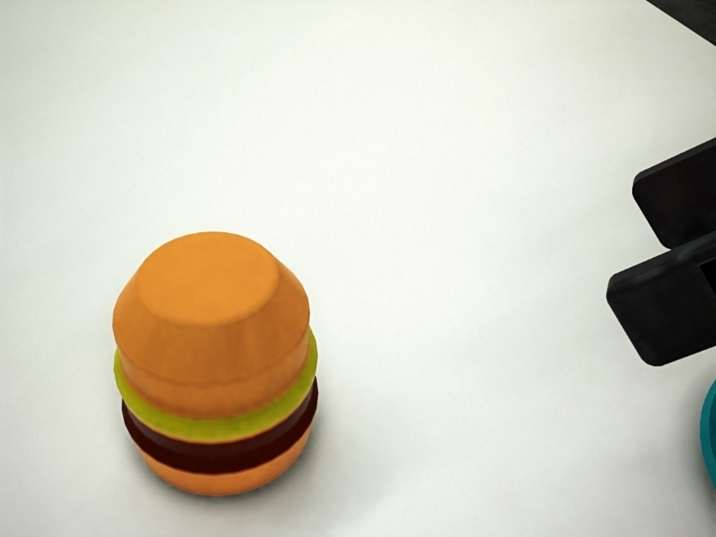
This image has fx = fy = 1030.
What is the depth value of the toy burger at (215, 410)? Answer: 251 mm
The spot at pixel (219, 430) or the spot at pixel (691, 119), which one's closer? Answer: the spot at pixel (219, 430)
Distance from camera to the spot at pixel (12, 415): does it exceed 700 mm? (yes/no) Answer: no
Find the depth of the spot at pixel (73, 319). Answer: 325 mm
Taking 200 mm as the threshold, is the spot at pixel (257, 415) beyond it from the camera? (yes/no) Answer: yes
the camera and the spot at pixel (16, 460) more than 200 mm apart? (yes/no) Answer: yes
